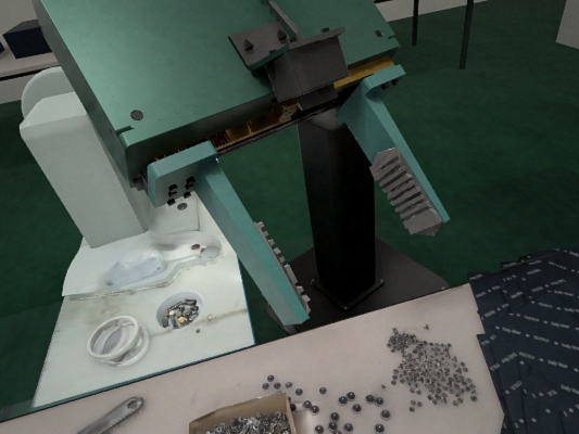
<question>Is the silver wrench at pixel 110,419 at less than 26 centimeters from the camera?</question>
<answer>No</answer>
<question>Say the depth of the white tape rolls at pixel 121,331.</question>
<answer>79.3 centimeters</answer>
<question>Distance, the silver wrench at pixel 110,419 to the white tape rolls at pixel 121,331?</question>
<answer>19.3 centimeters</answer>
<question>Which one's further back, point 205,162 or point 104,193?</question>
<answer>Point 104,193</answer>
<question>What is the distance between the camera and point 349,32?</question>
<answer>19.6 centimeters</answer>
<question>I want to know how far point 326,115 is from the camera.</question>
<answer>85.5 centimeters</answer>
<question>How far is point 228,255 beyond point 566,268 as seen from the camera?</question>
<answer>19.0 centimeters</answer>
